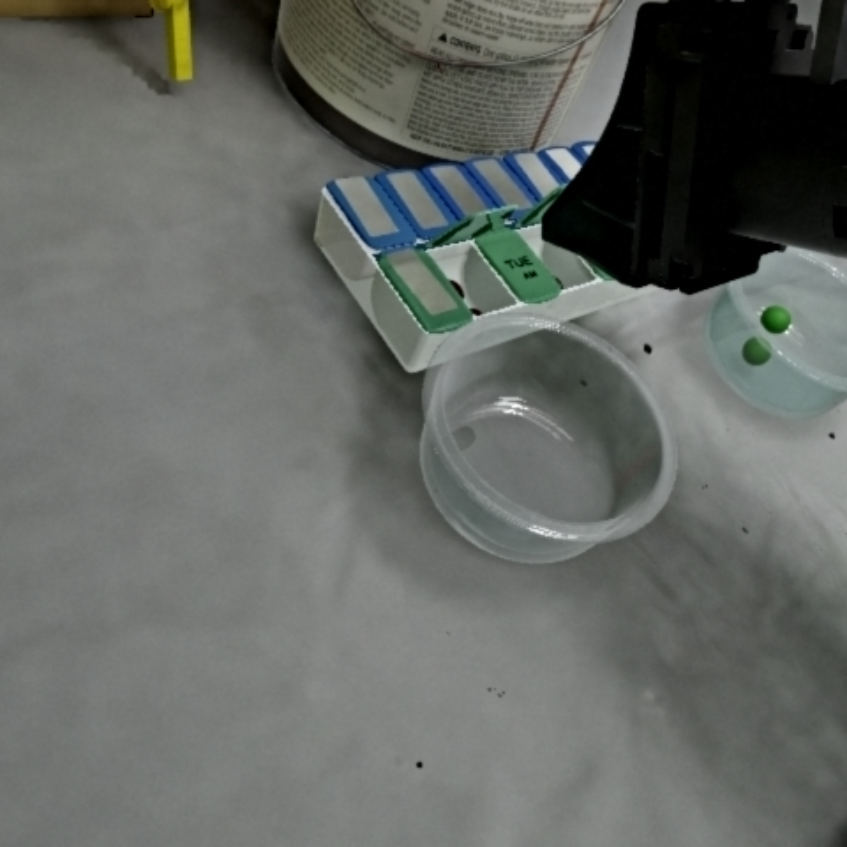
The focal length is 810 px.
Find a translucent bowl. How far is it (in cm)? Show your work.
Position in the image: (496, 447)
Opposite edges: (422, 437), (675, 437)
Apparent size = 675 − 422 = 253 px
Physical size ≈ 10.1 cm
Depth = focal length × physical size / apparent size = 810 × 10.1 / 253 = 32.3 cm
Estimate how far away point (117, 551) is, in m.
0.262
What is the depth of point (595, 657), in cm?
31.0
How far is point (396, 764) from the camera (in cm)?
26.0
